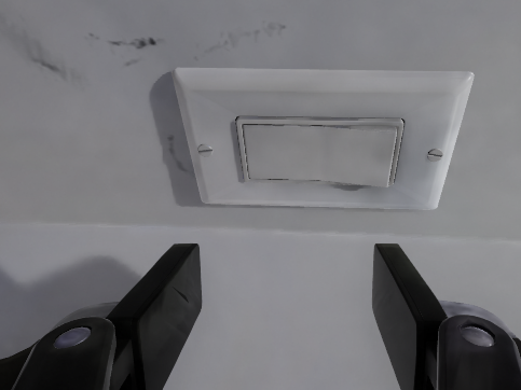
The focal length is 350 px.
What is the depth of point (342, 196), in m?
0.163
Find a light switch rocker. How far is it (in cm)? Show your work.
Pixel: (357, 159)
Edges: (246, 153), (392, 156)
Apparent span = √((392 - 246)² + (156 - 153)²) = 146 px
Real span ≈ 6.2 cm
Distance from the camera = focal length · real span / apparent span = 350 · 6.2 / 146 = 14.9 cm
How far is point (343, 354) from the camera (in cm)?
13.6
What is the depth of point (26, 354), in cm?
6.1
